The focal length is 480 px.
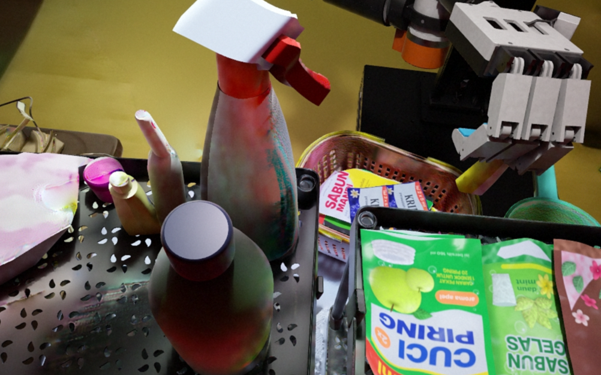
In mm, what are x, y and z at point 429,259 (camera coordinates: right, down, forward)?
(122, 68, 453)

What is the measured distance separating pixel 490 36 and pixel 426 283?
25.2 centimetres

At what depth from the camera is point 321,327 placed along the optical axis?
0.726 m

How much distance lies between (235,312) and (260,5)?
154mm

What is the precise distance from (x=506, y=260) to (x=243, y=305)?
1.000 ft

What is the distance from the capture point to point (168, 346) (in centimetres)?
37.6

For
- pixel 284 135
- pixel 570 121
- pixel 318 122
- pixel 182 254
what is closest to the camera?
pixel 182 254

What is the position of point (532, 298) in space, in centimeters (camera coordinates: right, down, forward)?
(21.2, 10.2, 43.7)

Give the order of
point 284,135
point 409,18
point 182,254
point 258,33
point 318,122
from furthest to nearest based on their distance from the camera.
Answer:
1. point 318,122
2. point 409,18
3. point 284,135
4. point 258,33
5. point 182,254

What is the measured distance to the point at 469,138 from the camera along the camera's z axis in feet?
1.678

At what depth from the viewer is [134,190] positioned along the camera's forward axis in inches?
14.10

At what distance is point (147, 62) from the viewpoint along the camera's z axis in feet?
6.560

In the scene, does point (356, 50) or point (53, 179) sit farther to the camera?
point (356, 50)

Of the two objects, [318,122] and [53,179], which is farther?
[318,122]

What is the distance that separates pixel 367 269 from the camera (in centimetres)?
44.5

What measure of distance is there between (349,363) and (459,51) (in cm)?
35.1

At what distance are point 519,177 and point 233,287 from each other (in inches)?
48.31

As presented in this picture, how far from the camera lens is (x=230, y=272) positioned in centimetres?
23.7

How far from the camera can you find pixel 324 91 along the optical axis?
0.274 m

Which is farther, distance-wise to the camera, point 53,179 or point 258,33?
point 53,179

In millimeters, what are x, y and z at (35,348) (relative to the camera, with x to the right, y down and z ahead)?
(-206, 125, 371)

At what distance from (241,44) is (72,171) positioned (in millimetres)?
248

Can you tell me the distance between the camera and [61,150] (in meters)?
0.816
